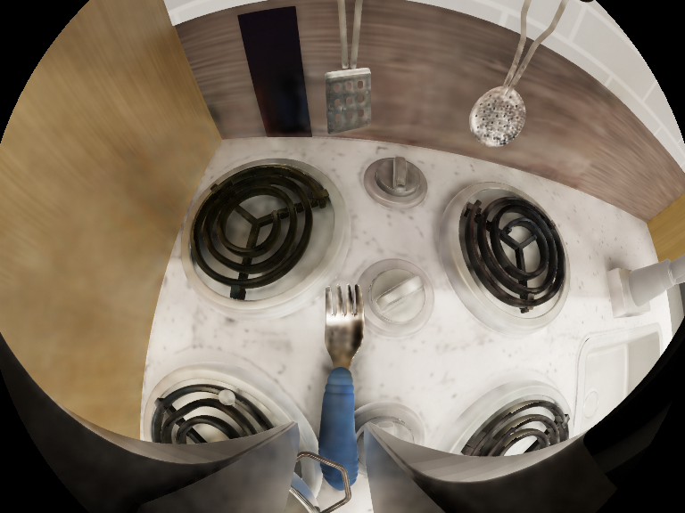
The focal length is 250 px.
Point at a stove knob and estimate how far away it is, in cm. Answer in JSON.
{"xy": [389, 302], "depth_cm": 13.8}
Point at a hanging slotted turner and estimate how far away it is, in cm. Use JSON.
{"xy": [349, 74], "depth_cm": 11.8}
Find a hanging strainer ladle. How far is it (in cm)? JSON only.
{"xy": [490, 136], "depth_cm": 14.1}
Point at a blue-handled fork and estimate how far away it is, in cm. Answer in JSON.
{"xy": [333, 446], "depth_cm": 10.7}
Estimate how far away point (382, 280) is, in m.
0.15
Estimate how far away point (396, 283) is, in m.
0.15
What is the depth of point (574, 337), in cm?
14.0
